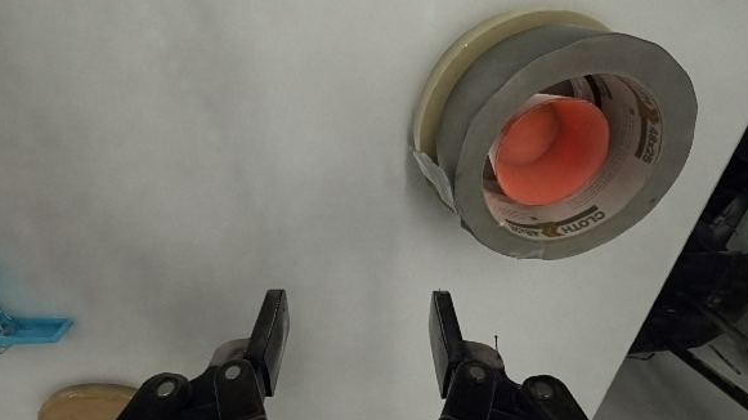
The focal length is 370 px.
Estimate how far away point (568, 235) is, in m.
0.187
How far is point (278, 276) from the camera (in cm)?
29.3
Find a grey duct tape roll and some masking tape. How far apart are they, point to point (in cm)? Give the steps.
Grey duct tape roll: pixel (519, 62), depth ≈ 14.6 cm
Masking tape: pixel (470, 41), depth ≈ 17.9 cm
Gap across the image ≈ 2.9 cm
Depth gap = 17.9 - 14.6 = 3.3 cm
Straight-line distance = sqrt(gap across the image^2 + depth gap^2) = sqrt(2.9^2 + 3.3^2) = 4.4 cm
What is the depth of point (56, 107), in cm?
21.8
